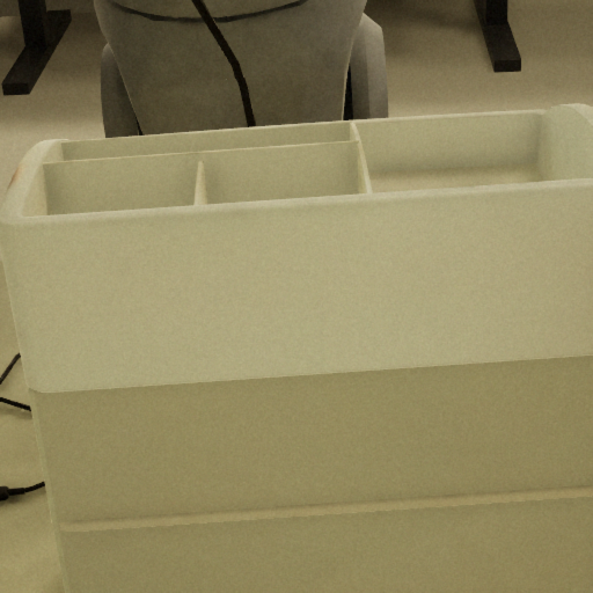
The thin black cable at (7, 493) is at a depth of 770 mm.
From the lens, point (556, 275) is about 485 mm away.
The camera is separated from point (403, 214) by 472 mm.
